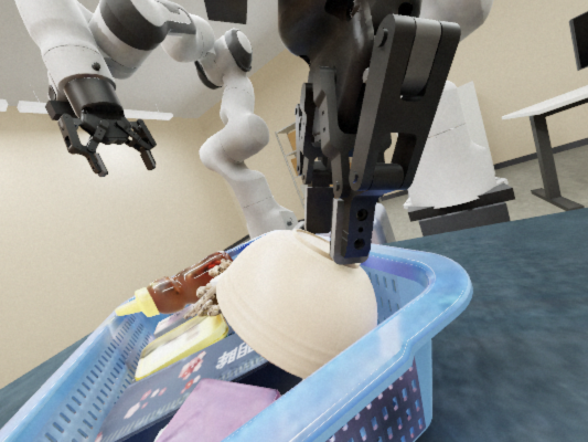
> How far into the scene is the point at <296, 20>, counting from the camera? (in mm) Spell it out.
one hundred twelve millimetres
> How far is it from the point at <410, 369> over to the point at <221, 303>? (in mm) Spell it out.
one hundred eight millimetres
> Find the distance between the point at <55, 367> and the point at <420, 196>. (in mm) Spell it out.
eight hundred fifty-nine millimetres
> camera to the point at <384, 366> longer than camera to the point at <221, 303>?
nope
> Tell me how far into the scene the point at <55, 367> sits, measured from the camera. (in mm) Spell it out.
four hundred sixty millimetres
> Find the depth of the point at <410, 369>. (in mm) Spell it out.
one hundred twenty millimetres
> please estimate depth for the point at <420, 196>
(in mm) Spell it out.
five hundred five millimetres
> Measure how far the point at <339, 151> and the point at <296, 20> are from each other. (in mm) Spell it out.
sixty-seven millimetres
